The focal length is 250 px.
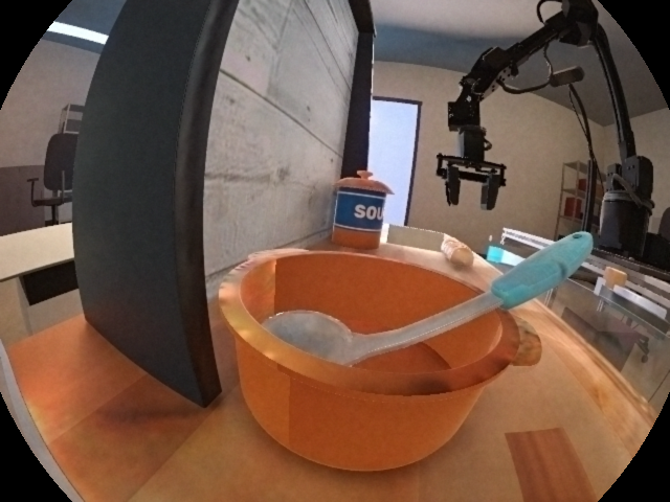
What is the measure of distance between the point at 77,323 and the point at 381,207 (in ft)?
1.010

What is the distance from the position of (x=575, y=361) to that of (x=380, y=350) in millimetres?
127

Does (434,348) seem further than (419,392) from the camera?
Yes

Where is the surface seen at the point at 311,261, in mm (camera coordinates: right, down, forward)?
(-10, 5, 107)

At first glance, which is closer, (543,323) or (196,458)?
(196,458)

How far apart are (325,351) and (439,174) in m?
0.282

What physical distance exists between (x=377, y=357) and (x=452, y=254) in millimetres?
222

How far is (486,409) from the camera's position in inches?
2.56

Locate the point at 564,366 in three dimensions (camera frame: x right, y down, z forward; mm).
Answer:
(121, 61, 82)

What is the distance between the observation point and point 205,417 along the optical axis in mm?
54

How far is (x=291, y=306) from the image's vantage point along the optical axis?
10.5cm

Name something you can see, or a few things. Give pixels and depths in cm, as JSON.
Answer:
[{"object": "soup can", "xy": [359, 224], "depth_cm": 29.8}, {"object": "bread", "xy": [463, 254], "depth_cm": 26.5}, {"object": "ladle", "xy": [319, 339], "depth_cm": 8.8}]

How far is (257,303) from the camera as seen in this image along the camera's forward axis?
0.084 meters

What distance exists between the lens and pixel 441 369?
86 mm

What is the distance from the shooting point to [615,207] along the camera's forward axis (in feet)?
0.558

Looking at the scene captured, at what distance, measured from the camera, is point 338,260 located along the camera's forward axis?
0.368 feet

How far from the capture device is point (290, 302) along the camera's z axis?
0.342 feet

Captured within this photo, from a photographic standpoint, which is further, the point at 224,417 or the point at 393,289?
the point at 393,289
